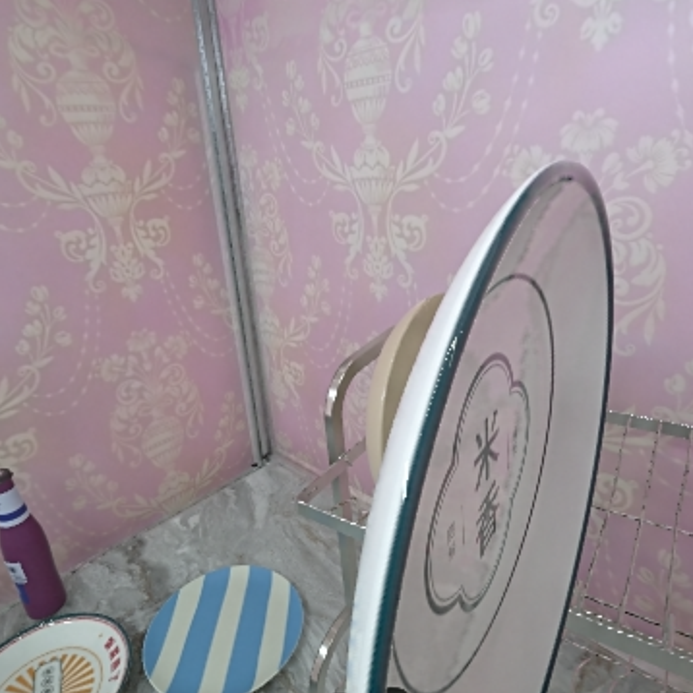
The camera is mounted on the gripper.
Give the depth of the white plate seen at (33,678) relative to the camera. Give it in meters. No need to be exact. 0.60 m
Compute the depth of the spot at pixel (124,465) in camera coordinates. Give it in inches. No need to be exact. 34 in
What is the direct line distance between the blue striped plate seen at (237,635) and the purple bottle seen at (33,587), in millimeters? 283 mm
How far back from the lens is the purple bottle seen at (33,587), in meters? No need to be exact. 0.66 m
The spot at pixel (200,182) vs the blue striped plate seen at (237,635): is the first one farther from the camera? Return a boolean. true
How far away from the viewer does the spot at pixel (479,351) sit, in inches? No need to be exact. 6 in
